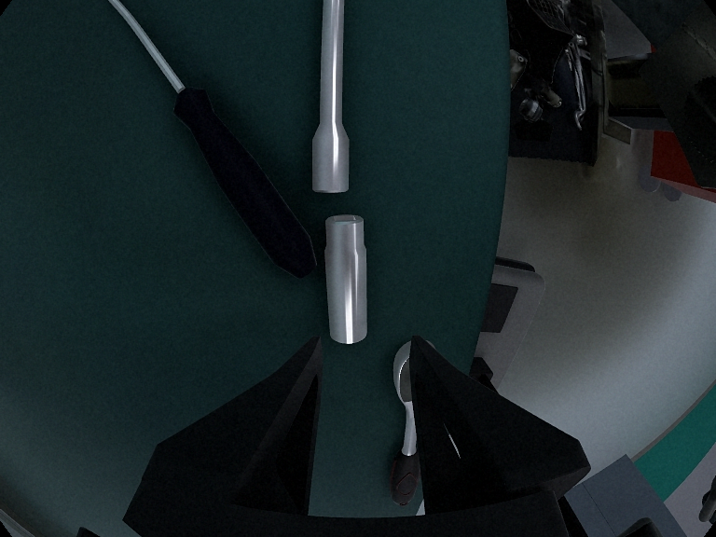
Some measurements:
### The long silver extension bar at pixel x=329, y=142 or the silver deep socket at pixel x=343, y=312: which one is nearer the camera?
long silver extension bar

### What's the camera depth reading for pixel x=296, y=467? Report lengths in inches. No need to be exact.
3

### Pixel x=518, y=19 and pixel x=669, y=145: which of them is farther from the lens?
pixel x=669, y=145

